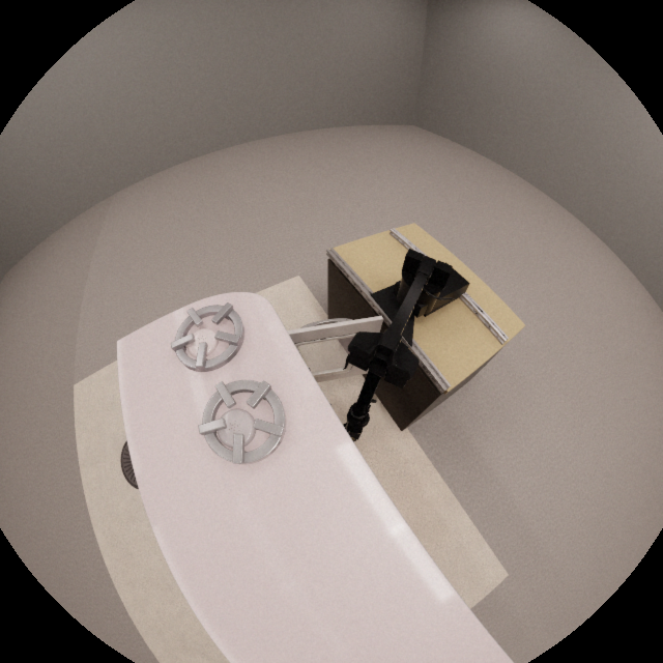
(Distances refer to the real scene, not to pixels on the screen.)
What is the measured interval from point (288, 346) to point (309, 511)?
10.30 inches

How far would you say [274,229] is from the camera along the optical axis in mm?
1451

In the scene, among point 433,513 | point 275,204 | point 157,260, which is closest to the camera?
point 433,513

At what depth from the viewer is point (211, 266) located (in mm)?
1275

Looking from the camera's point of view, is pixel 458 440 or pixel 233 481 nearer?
pixel 233 481

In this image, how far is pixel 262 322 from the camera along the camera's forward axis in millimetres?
468

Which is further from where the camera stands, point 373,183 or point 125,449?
point 373,183

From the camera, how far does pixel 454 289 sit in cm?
59.0

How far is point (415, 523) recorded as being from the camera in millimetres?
650

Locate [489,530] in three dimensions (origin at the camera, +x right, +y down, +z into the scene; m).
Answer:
(0.533, 0.673, 0.604)

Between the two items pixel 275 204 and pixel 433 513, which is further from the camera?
pixel 275 204

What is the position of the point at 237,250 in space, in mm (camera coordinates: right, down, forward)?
(-513, -445, 1347)

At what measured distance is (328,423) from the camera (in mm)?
369

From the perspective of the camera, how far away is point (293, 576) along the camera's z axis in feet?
0.79

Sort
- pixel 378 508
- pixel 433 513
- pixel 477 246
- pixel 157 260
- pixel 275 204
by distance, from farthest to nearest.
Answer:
pixel 275 204
pixel 477 246
pixel 157 260
pixel 433 513
pixel 378 508

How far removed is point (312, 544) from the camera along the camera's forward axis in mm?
270

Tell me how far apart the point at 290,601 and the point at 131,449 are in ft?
1.11

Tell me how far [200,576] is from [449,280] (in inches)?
30.40

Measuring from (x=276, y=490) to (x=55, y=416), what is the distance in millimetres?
1380

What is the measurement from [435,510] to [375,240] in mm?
893

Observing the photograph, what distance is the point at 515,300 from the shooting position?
1.17m

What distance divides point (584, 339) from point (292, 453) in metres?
1.68

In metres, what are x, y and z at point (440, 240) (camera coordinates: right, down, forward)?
(0.649, -0.538, 1.423)
